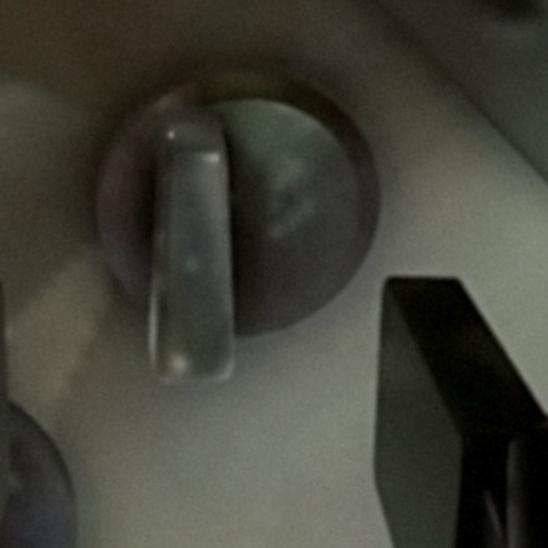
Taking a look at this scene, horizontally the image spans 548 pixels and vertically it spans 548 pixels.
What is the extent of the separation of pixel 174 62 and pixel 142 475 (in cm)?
6.4

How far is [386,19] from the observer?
7.07 inches

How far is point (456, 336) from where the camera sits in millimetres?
110

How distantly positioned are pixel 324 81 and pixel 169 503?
0.069m

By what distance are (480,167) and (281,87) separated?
3.3 cm

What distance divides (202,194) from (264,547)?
0.070 meters

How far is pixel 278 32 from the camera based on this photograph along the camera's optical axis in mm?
178

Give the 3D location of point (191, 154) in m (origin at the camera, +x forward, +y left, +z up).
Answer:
(0.163, 0.010, 0.014)

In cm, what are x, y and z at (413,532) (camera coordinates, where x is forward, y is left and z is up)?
(10.9, -1.1, -2.0)

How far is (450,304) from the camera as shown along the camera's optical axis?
11.7 centimetres

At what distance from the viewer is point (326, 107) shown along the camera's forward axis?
17.7 centimetres

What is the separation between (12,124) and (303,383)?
0.190ft

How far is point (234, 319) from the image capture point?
7.34 inches

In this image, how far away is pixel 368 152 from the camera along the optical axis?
18.1cm

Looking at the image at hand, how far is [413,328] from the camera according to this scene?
112 millimetres

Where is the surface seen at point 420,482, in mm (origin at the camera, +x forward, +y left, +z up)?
(106, -11, -16)

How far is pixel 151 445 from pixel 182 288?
0.129 ft

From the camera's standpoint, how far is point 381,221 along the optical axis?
19.2 cm
